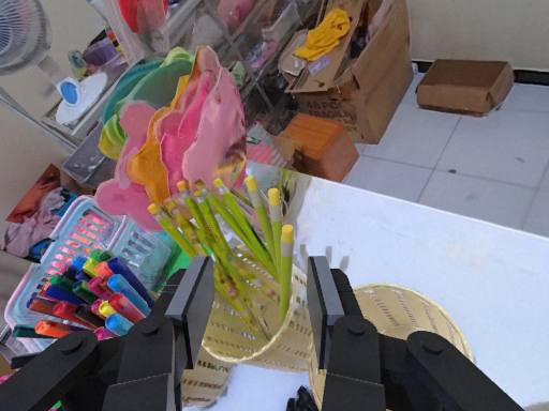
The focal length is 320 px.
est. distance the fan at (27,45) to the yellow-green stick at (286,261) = 123.3 centimeters.
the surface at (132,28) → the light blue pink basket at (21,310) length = 33.1 centimeters.
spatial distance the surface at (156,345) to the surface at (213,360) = 22.7 centimeters.
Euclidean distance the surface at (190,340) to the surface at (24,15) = 123.5 centimeters.
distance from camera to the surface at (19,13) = 91.4 centimeters.
